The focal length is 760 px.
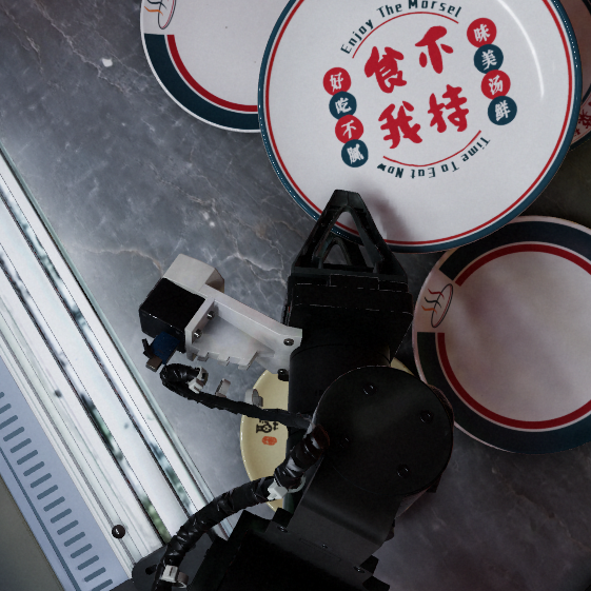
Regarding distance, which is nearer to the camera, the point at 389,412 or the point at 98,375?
the point at 389,412

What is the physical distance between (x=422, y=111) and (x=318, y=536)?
284mm

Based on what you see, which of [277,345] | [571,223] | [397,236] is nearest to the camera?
[277,345]

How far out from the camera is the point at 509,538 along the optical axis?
59.5 centimetres

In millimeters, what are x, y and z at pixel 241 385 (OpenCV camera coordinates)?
(-43, 72, 610)

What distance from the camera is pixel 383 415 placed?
12.42 inches

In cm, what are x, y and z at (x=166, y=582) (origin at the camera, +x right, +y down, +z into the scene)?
(-6.0, 13.3, 35.1)

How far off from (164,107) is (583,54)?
33.1 cm

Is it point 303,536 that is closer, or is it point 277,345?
point 303,536

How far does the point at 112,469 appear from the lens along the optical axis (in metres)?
0.61

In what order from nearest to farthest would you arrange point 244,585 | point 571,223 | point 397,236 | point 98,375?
point 244,585
point 397,236
point 571,223
point 98,375

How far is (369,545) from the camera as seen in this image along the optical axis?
301 mm

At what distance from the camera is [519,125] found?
47.7 cm

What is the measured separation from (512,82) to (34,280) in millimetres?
397

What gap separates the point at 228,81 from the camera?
2.003 feet

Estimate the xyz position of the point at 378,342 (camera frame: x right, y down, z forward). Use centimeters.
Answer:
(4.6, 2.6, 41.8)

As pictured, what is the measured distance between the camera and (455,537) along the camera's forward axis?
0.60m

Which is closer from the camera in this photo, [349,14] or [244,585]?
[244,585]

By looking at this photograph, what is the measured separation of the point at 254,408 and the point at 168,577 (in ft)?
0.30

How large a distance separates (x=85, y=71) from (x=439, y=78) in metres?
0.30

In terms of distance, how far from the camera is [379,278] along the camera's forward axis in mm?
421

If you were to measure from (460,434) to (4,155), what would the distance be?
0.44 m

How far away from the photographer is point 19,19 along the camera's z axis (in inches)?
24.73
